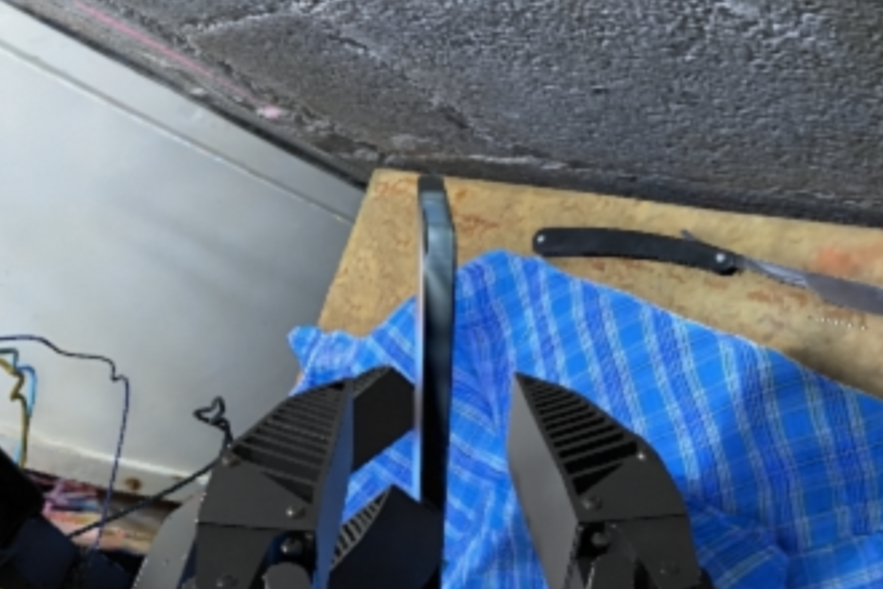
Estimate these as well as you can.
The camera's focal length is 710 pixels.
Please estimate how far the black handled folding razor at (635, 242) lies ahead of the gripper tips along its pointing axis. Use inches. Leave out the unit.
8.5
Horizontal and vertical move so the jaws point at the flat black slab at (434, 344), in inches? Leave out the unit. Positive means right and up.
(0.0, 0.6)
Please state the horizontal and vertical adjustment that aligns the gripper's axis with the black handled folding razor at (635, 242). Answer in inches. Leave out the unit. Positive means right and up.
(5.0, -0.8)
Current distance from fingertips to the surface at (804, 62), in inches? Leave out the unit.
6.7
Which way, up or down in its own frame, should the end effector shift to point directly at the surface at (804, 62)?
up
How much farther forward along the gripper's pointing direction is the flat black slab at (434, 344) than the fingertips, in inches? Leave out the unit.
0.4
